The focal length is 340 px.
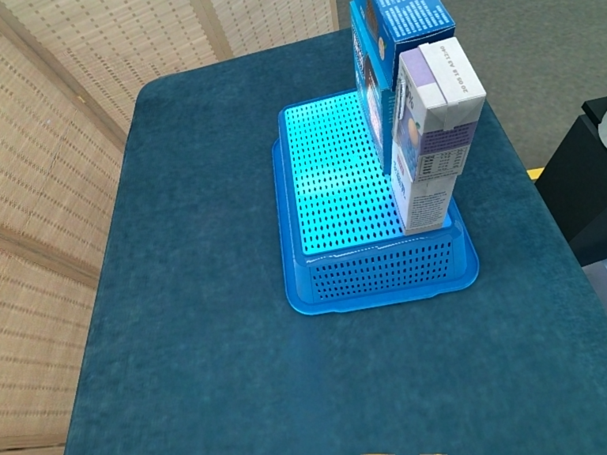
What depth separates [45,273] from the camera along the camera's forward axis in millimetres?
1028

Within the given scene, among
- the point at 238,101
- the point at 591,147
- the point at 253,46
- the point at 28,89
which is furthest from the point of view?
the point at 253,46

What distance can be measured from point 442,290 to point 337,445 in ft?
0.753

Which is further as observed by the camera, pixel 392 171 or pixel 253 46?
pixel 253 46

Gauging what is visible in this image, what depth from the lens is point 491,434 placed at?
369 millimetres

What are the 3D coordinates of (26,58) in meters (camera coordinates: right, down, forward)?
(-0.805, -0.489, 0.968)

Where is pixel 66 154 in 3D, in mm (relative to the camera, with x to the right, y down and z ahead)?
(-774, -238, 1090)

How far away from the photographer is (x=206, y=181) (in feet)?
2.078

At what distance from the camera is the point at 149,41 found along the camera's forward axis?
1.065 metres

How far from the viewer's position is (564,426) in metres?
0.360

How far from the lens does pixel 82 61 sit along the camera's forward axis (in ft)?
3.426

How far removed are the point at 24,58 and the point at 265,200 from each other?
36.97 inches

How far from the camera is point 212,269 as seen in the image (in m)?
0.540

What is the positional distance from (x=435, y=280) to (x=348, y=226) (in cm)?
14.6

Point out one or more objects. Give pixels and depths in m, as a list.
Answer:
- white drink carton (418, 208): 0.334 m
- blue basket (458, 235): 0.384 m

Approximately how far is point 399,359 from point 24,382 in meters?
1.089

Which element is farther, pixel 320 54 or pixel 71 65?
pixel 71 65

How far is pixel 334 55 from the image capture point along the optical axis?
730mm
